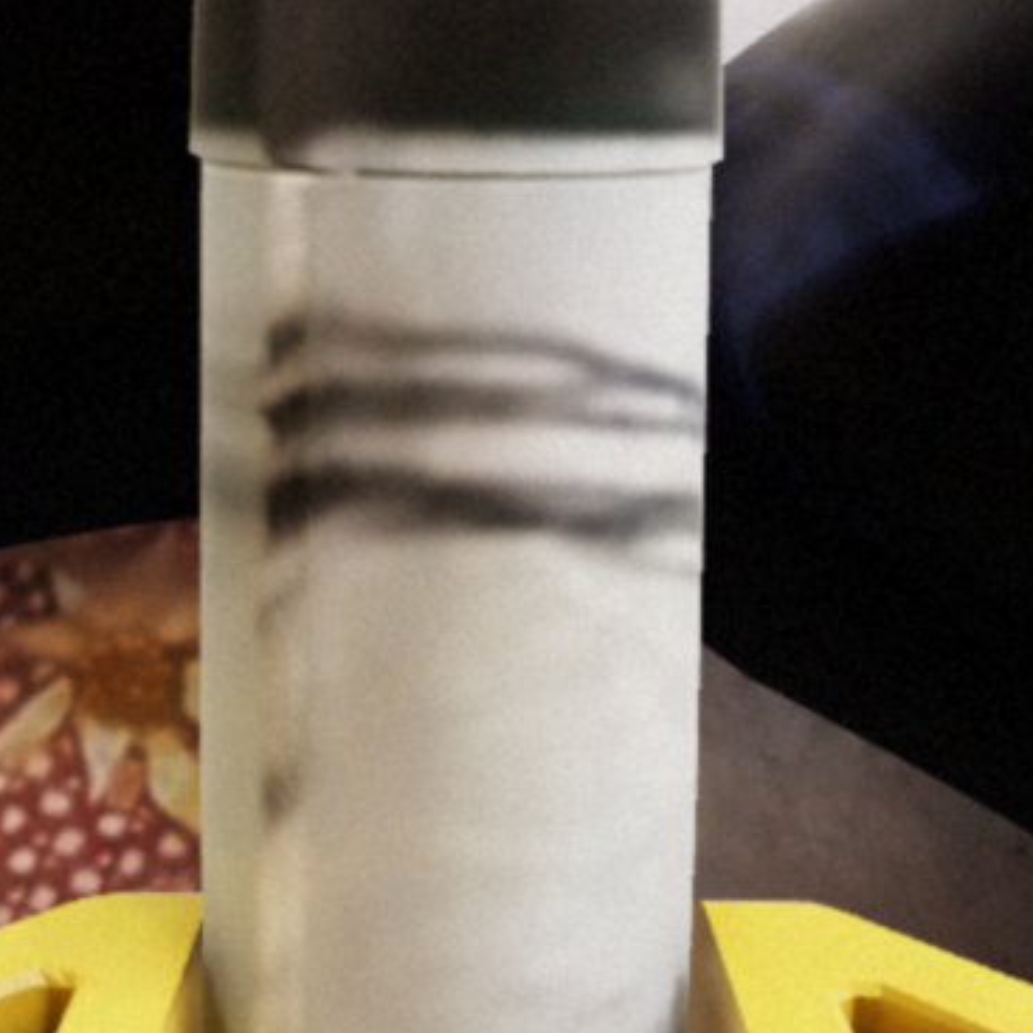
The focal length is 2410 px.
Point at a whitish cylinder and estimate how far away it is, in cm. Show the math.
Pixel: (471, 299)
Endpoints: (200, 685), (697, 685)
Apparent span = 697 − 200 = 497 px
Physical span ≈ 1.7 cm
Distance from the camera = focal length × physical span ÷ apparent span = 2410 × 1.7 ÷ 497 = 8.2 cm
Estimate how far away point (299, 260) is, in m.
0.079
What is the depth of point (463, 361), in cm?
7.8
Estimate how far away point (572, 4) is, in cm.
7.7
